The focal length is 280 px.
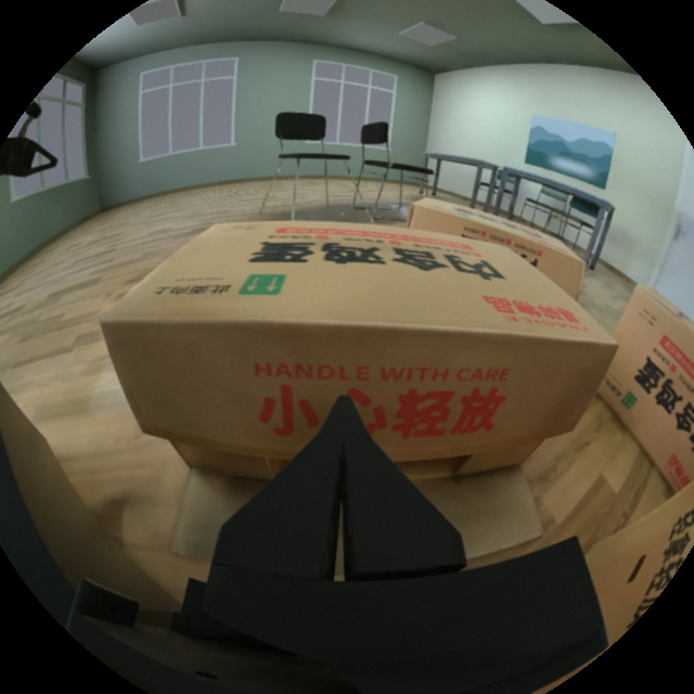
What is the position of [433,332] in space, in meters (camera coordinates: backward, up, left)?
(-0.216, 0.012, -0.070)

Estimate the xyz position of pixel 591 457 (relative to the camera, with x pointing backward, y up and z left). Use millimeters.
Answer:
(-429, -259, -575)

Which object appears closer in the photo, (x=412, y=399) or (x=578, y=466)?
(x=412, y=399)

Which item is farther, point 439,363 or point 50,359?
point 50,359

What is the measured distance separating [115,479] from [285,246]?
0.504 m

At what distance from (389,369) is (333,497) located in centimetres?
18.4

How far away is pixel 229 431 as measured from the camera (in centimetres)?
25.3

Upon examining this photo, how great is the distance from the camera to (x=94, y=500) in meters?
0.287

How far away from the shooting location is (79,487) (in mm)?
292

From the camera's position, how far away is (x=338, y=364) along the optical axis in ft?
0.735

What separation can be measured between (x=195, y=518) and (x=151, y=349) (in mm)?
287

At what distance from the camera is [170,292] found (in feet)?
0.772

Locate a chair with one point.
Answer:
(316, 156)

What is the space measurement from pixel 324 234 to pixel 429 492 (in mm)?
445

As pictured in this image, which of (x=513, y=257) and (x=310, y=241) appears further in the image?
(x=513, y=257)

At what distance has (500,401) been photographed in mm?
254

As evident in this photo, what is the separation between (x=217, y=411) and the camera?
24.2 centimetres

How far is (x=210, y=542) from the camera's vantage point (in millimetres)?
296
